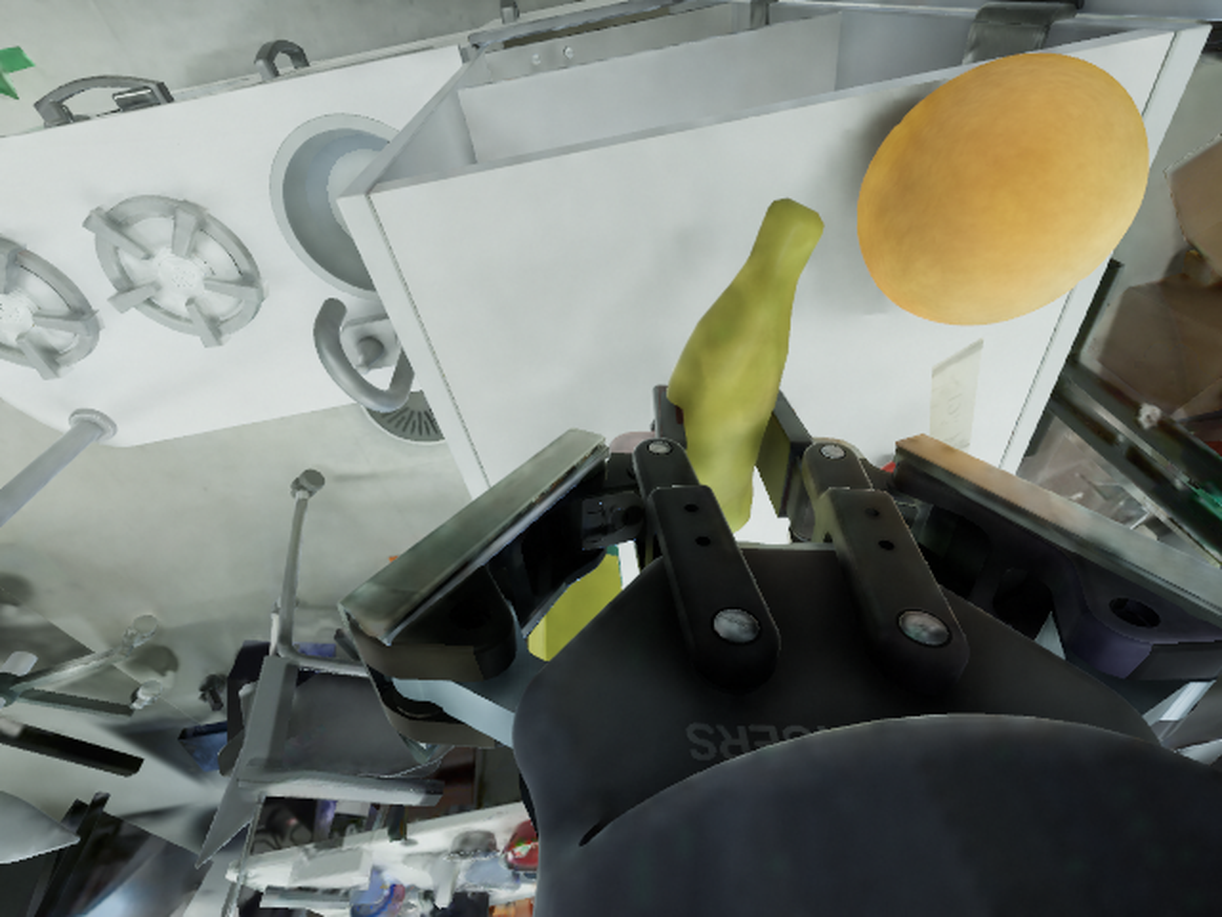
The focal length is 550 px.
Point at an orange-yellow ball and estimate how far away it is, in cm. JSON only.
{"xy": [955, 226], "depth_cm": 13.2}
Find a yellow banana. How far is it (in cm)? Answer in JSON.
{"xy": [724, 383], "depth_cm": 13.9}
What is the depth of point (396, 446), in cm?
123.6
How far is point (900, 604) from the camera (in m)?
0.08
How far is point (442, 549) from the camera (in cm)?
8.8
